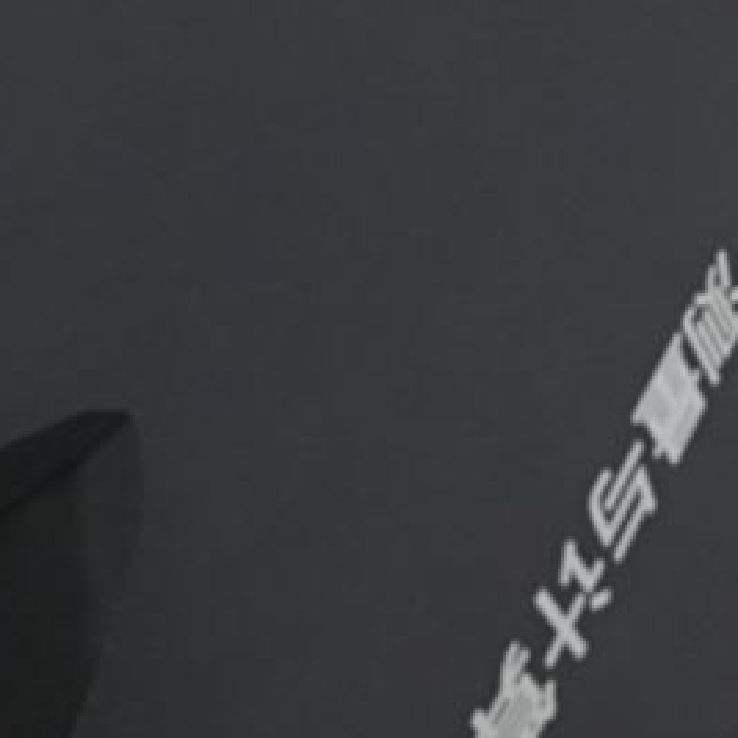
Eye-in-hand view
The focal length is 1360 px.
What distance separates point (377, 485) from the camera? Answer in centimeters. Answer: Looks like 20.1 centimeters.
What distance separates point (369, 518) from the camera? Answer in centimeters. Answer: Looks like 20.1 centimeters.
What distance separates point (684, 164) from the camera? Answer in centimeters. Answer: Looks like 25.1 centimeters.
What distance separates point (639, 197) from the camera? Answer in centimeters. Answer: Looks like 24.1 centimeters.
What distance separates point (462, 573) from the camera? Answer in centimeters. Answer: Looks like 21.9 centimeters.
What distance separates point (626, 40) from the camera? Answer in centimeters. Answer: Looks like 23.2 centimeters.
